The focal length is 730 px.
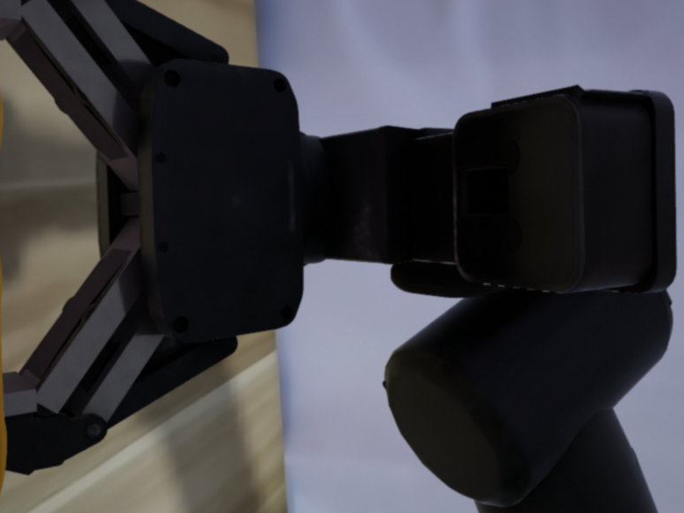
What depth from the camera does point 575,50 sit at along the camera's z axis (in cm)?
46.6

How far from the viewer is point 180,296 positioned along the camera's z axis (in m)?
0.203

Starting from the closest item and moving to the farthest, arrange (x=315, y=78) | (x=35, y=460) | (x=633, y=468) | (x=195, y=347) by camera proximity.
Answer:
(x=35, y=460)
(x=195, y=347)
(x=633, y=468)
(x=315, y=78)

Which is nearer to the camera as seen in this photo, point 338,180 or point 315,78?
point 338,180

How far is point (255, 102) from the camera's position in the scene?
0.699 feet

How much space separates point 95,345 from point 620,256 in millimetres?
138

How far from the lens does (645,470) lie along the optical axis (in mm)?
486

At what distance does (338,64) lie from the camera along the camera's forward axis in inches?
20.32

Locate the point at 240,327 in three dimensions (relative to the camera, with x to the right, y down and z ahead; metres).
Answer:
(-0.030, 0.021, 0.214)

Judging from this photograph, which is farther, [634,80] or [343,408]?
[343,408]

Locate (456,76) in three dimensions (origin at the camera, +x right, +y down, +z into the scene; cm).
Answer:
(7.8, -12.2, 49.4)

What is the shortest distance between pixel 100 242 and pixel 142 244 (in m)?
0.040

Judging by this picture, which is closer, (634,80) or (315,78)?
(634,80)

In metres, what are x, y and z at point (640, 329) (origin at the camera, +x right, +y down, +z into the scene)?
(0.128, 0.031, 0.316)

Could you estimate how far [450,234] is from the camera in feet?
0.658

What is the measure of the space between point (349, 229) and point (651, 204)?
97 mm

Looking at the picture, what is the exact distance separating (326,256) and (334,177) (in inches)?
1.08

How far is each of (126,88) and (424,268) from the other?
0.484 feet

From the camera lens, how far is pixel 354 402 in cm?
55.3

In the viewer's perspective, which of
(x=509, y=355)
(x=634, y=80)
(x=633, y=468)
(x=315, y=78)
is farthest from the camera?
(x=315, y=78)

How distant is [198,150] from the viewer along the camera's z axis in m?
0.204

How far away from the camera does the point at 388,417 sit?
0.545m

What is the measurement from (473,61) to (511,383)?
10.90 inches
